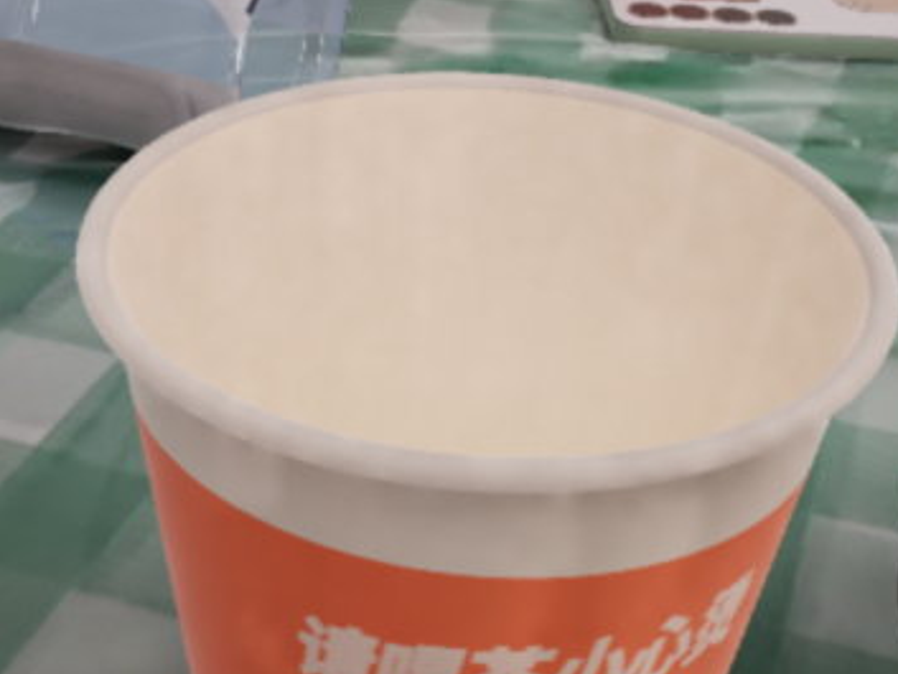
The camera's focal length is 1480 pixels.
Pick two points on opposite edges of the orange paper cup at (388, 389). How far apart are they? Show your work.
True size ≈ 7.2 cm
Opposite edges: (109, 345), (814, 456)
Size in the image = √((814 − 109)² + (456 − 345)²) = 714 px
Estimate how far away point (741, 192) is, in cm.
19.5
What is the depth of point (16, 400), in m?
0.32
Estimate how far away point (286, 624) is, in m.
0.16
